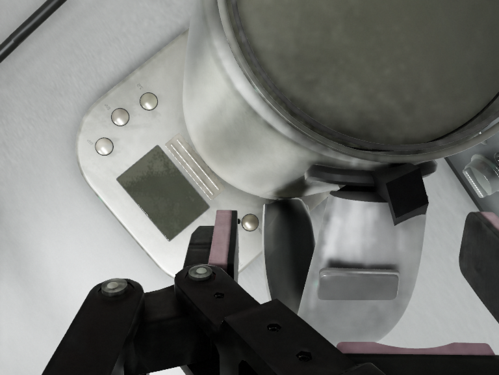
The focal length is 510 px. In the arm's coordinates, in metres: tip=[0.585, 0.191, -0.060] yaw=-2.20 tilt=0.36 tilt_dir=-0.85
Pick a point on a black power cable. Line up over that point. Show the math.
Black power cable: pixel (37, 15)
Where the gripper would land: (340, 224)
Gap right in the image ≈ -0.158 m
Gap up in the image ≈ 0.121 m
Image right, in the arm's axes = (cos(yaw), sin(yaw)) = (cos(-2.20), sin(-2.20)) = (-0.589, -0.808)
Image up, in the arm's axes = (-sin(yaw), cos(yaw)) = (0.808, -0.589)
Move = gap right × image right + gap up × image up = -0.158 × (-0.589, -0.808) + 0.121 × (0.808, -0.589) = (0.191, 0.056) m
Goal = tip + move = (0.585, 0.191) + (0.191, 0.056) = (0.776, 0.247) m
Distance to move = √(0.191² + 0.056²) = 0.199 m
Lined up before the move (within 0.02 m)? 0.199 ≥ 0.02, so no
